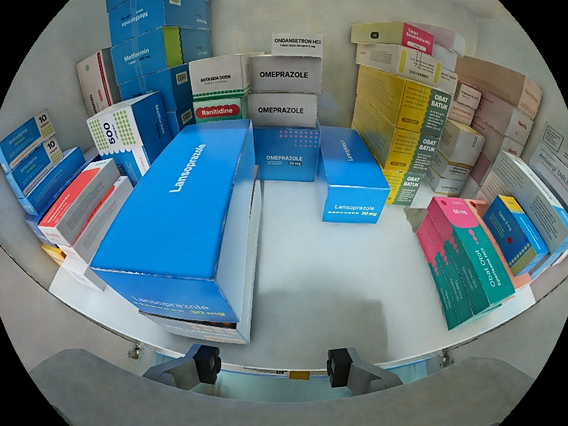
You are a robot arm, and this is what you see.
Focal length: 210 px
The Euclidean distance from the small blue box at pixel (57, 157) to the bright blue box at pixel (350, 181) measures 391 millimeters.
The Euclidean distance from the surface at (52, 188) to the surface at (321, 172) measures 373 millimeters.
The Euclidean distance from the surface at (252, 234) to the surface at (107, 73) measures 338 millimeters.
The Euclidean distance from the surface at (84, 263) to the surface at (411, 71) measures 450 millimeters.
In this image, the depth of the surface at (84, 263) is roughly 155 millimeters.
